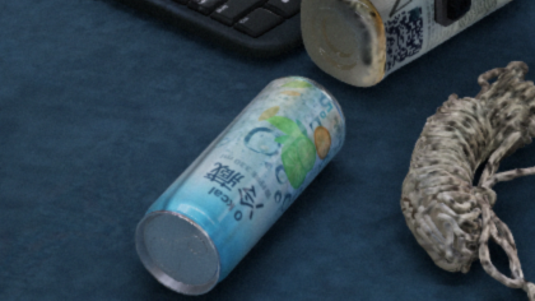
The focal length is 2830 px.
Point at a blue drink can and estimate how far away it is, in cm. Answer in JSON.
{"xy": [214, 199], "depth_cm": 153.3}
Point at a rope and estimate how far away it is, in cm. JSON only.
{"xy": [437, 162], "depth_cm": 158.1}
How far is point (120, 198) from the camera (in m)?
1.627
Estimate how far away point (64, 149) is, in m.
1.669
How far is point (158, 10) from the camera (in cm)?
177.6
